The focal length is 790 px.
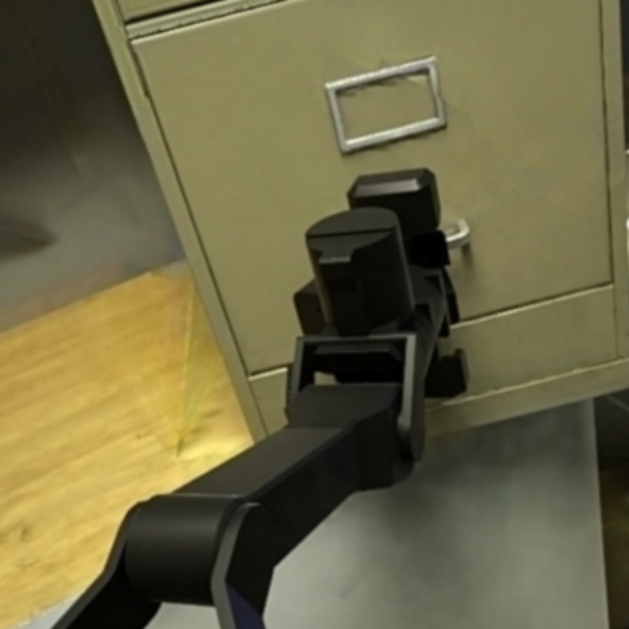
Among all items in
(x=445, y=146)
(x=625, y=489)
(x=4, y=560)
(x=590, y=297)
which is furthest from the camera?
(x=625, y=489)

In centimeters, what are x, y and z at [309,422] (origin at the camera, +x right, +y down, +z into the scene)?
(-0.3, 5.7, 41.1)

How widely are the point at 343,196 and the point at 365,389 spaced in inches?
9.96

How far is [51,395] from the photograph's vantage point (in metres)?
1.049

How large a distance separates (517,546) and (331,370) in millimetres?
660

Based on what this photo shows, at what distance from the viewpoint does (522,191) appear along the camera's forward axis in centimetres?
67.0

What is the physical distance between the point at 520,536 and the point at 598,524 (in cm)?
14.7

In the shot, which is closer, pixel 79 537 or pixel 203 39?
pixel 203 39

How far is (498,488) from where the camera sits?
0.960 metres

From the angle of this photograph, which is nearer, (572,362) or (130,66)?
(130,66)

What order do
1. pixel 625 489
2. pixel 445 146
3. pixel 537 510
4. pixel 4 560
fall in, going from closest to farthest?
pixel 445 146
pixel 4 560
pixel 537 510
pixel 625 489

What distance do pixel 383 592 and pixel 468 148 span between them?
555 mm

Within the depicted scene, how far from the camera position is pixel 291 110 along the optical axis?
0.621 metres

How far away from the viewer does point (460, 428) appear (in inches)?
30.79

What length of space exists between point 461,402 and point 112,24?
45.4 cm

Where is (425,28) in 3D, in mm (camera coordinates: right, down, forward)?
(84, -216, 600)

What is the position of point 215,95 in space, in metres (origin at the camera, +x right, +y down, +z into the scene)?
(-0.075, -0.167, 0.611)

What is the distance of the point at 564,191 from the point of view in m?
0.673

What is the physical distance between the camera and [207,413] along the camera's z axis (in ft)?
3.036

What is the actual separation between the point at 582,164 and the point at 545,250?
0.265 feet

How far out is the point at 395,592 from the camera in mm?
946

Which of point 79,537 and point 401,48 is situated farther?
point 79,537

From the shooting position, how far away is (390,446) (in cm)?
42.2
